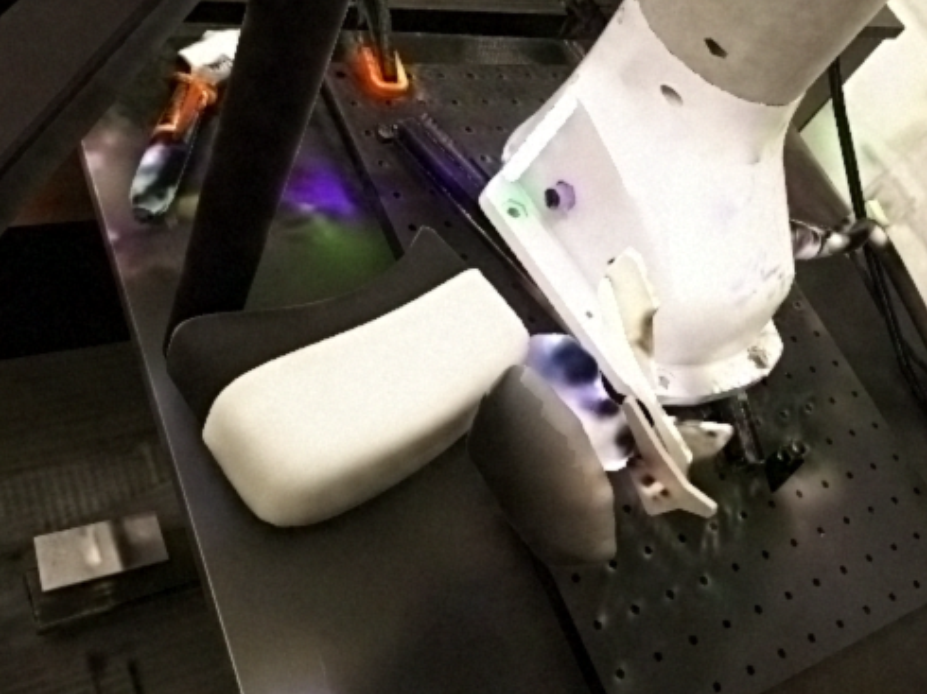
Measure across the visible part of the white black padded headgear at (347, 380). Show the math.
True size ≈ 23.2 cm
Endpoints: (166, 361), (674, 416)
Size in the image = √((674 - 166)² + (416 - 361)²) = 511 px
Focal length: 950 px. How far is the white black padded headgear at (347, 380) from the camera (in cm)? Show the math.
Depth = focal length × true size / size in the image = 950 × 23.2 / 511 = 43.1 cm
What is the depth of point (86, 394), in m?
1.242
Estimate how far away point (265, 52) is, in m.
0.321
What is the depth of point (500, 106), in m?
0.678
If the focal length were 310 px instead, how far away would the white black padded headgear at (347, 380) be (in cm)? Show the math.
Depth = focal length × true size / size in the image = 310 × 23.2 / 511 = 14.1 cm
